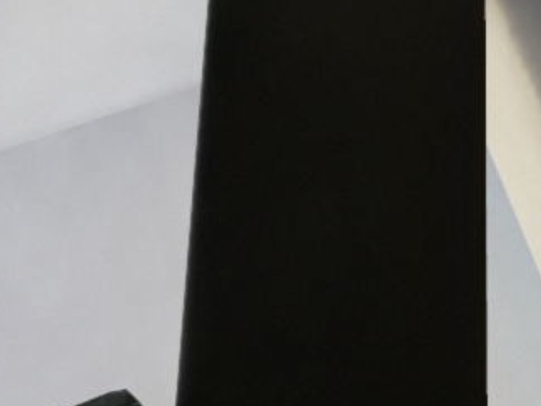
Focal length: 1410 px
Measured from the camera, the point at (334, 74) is 0.12 metres away.
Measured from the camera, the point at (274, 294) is 0.11 metres away.
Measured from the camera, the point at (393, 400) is 0.11 metres away.
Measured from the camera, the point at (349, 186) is 0.11 metres away.
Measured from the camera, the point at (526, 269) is 0.60 metres away.
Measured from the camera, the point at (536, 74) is 0.44 metres away.
